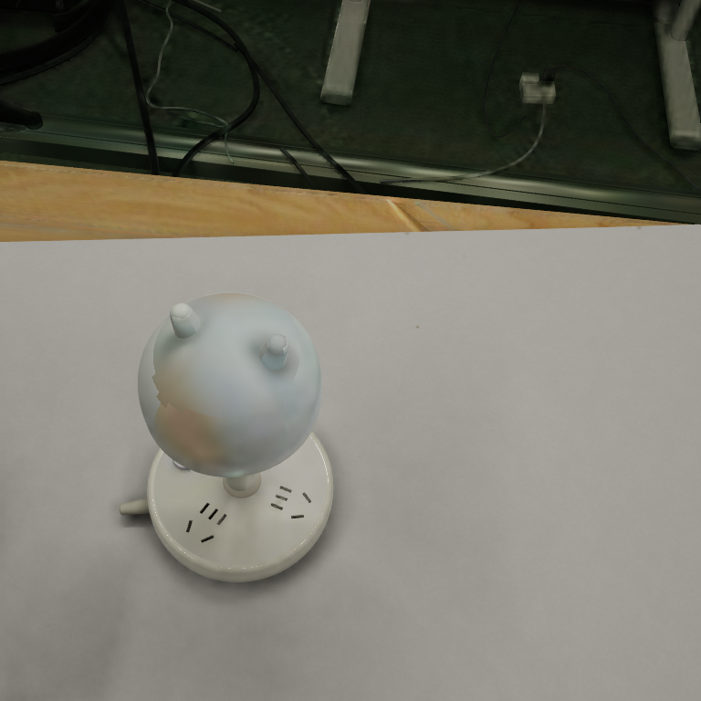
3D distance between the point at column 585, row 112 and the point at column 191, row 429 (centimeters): 153.9
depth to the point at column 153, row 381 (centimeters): 36.6
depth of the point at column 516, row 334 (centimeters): 61.8
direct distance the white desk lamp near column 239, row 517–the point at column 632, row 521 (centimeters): 26.2
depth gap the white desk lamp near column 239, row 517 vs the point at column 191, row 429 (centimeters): 13.2
